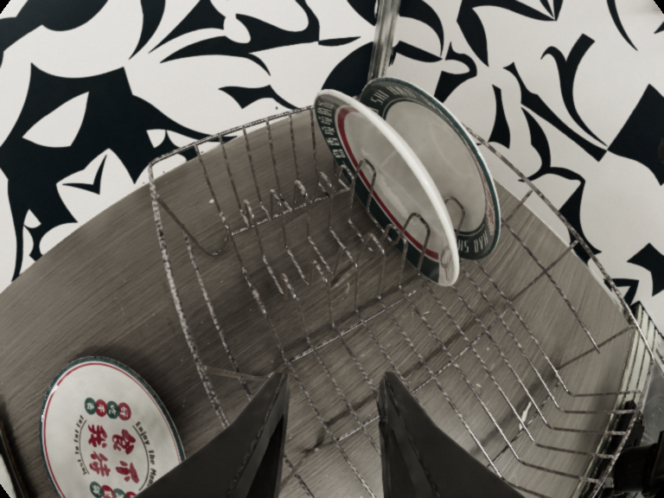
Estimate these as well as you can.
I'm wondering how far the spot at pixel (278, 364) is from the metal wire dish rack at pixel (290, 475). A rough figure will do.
12 centimeters
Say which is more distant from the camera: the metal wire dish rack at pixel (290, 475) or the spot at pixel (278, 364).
The spot at pixel (278, 364)
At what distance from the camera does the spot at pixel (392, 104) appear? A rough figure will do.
24 centimeters
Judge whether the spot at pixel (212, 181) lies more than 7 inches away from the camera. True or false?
True
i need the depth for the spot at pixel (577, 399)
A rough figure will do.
22 centimeters
